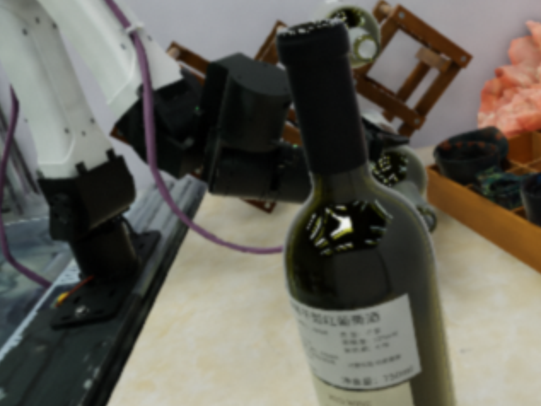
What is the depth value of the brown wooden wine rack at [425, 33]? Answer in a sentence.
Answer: The depth at the brown wooden wine rack at [425, 33] is 70.4 cm.
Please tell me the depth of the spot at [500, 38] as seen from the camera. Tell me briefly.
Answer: The depth at the spot at [500, 38] is 86.2 cm.
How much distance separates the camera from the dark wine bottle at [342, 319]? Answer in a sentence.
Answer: From the lens, the dark wine bottle at [342, 319] is about 24.7 cm away.
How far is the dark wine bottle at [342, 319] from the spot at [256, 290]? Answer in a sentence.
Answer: The dark wine bottle at [342, 319] and the spot at [256, 290] sit about 38.3 cm from each other.
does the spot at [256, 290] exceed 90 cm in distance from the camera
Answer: No.
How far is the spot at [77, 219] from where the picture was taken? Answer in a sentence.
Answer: The camera sees the spot at [77, 219] at a depth of 65.2 cm.
